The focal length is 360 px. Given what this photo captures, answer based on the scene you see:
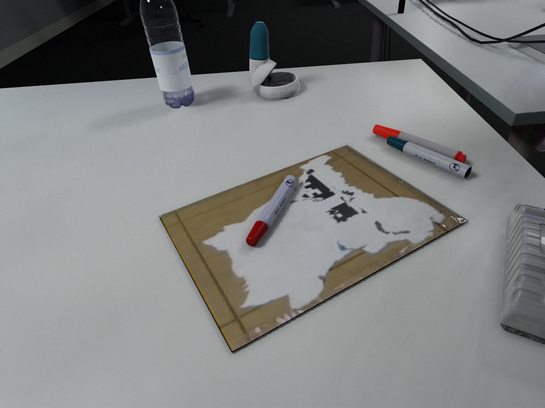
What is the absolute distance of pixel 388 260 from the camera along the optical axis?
0.36 m

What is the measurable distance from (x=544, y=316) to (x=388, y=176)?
0.24 meters

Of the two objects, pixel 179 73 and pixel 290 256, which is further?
pixel 179 73

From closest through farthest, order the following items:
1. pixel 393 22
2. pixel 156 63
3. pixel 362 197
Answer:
pixel 362 197
pixel 156 63
pixel 393 22

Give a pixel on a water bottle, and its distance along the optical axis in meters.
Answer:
[174,94], 0.666 meters

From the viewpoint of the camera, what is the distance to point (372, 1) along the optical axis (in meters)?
1.24

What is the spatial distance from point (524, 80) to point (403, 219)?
45.1cm

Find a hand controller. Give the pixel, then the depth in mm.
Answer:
[257, 60], 677 mm

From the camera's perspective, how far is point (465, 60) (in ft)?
2.43

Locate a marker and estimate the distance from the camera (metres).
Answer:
(426,155), 0.482 metres

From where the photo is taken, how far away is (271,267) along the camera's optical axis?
0.36 metres

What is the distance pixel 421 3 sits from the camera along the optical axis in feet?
3.84

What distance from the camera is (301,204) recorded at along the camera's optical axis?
43.7 centimetres

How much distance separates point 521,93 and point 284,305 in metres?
0.57

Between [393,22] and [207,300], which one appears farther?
[393,22]

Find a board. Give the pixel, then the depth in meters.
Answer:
(297, 255), 0.373 meters

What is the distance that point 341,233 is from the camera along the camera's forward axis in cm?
39.4

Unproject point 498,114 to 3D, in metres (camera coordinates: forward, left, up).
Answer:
(0.589, -0.374, 0.148)

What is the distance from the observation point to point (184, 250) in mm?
390

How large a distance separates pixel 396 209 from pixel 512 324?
168 millimetres

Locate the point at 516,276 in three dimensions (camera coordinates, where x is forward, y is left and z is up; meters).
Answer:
(0.286, -0.196, -0.058)
